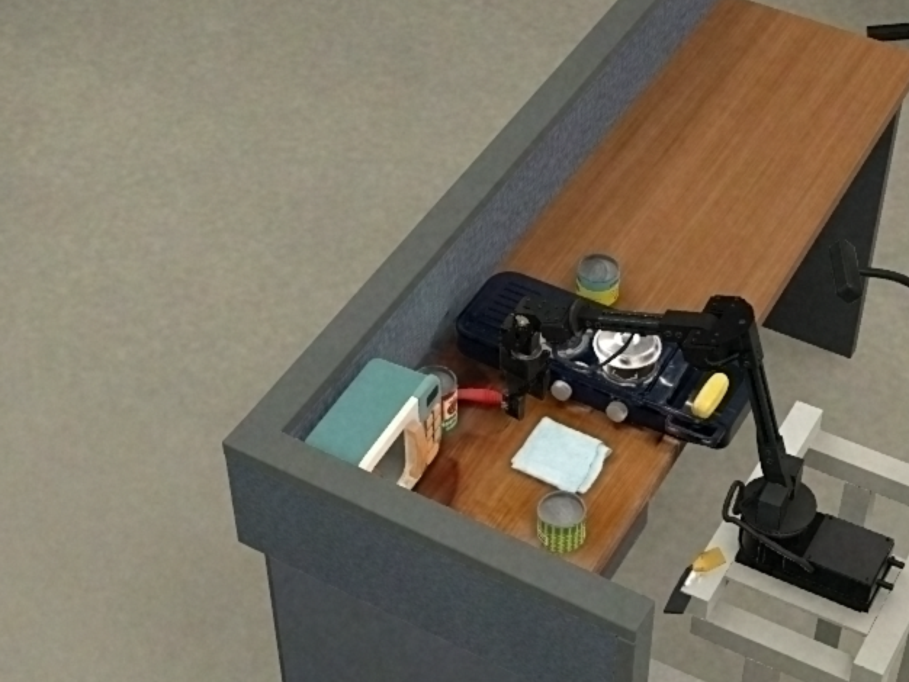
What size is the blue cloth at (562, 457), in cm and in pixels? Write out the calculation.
Actual size ≈ 11.4 cm
Endpoints: (525, 440), (597, 473)
Apparent size = √((597 - 525)² + (473 - 440)²) = 79 px
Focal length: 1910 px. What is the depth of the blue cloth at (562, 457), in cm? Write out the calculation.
Depth = focal length × actual size / apparent size = 1910 × 11.4 / 79 = 275.6 cm
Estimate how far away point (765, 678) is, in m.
2.515
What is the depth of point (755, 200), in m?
3.031
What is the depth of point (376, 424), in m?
2.468
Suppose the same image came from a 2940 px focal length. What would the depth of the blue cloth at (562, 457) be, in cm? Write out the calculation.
Depth = focal length × actual size / apparent size = 2940 × 11.4 / 79 = 424.3 cm
